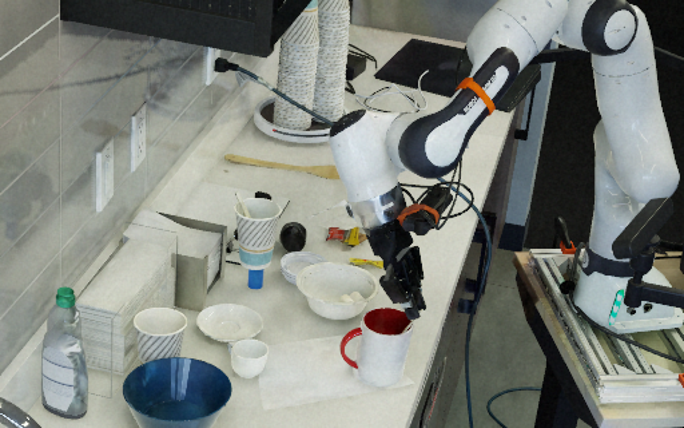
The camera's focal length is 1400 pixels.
distance from the blue bowl near (162, 384) to the white plate near (231, 317): 0.9 feet.
3D distance between the white paper sheet near (319, 357) and the surface at (613, 7): 2.6 feet.
the paper cup near (261, 224) camera distance: 8.4 feet.
the white plate near (231, 317) range from camera: 8.3 feet.
dist the surface at (420, 190) to the paper cup near (261, 224): 2.0 feet.
distance from camera to the blue bowl near (162, 384): 7.6 feet.
